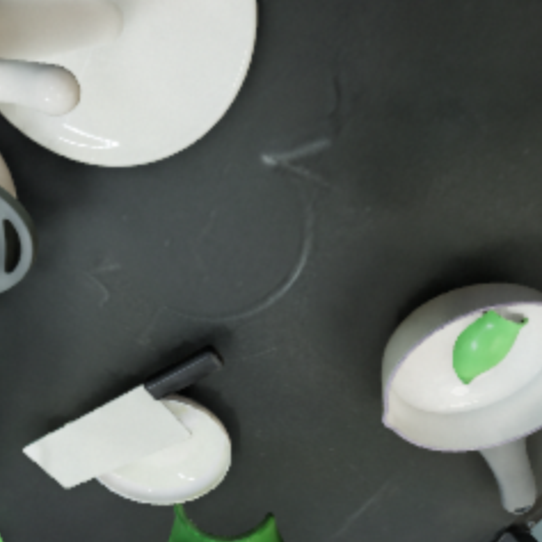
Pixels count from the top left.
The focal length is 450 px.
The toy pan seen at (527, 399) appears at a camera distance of 0.321 m.
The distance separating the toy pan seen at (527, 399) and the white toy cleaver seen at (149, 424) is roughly 0.237 m.
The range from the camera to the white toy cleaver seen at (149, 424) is 0.302 m.
